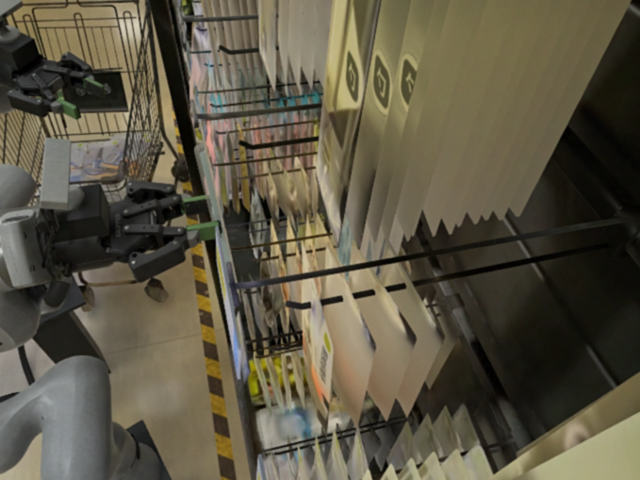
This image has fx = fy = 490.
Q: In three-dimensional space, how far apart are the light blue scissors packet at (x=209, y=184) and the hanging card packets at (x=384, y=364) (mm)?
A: 257 mm
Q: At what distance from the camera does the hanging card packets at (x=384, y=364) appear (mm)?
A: 432 mm
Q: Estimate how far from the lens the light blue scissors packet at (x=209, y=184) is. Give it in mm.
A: 521 mm
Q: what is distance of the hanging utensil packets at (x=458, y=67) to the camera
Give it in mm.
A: 235 mm
